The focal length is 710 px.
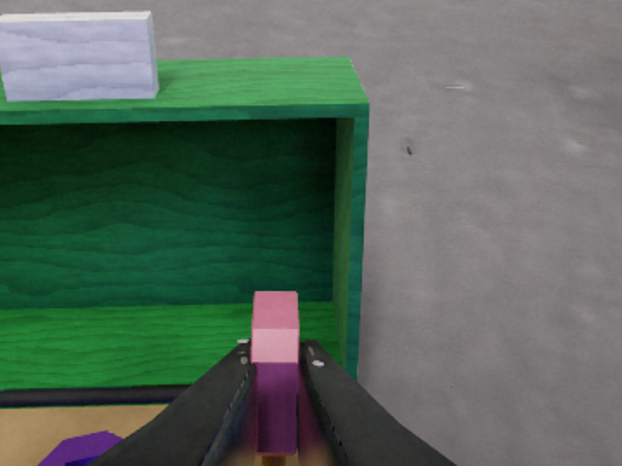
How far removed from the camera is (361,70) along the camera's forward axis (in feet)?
1.374

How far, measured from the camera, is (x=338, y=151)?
0.173 metres

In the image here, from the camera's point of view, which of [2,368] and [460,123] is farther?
[460,123]

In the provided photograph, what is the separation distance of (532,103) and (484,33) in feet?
0.377

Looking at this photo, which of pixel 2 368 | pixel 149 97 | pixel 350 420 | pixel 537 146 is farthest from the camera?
pixel 537 146

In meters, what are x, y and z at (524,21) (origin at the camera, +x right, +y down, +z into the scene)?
(0.148, -0.147, 0.498)

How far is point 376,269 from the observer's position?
0.838 ft

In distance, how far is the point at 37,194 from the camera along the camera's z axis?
18.1 cm

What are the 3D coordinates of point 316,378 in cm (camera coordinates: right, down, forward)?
(0.1, 2.3, 11.1)

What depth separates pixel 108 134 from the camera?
174 millimetres

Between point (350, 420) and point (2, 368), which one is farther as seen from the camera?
point (2, 368)

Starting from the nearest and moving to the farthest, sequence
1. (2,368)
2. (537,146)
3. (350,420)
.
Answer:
(350,420) → (2,368) → (537,146)

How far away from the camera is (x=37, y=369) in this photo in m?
0.174

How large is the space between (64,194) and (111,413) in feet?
0.186

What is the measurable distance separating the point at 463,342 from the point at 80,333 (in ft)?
0.377

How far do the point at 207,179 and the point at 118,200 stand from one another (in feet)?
0.078

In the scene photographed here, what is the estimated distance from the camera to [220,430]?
94 mm

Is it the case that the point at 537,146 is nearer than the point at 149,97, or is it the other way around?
the point at 149,97

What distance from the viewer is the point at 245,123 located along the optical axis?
17.5cm

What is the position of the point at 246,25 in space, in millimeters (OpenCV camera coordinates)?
(-45, -145, 490)

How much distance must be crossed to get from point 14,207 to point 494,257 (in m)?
0.166

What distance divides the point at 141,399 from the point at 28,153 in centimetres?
6.7

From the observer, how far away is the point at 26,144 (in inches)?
6.85
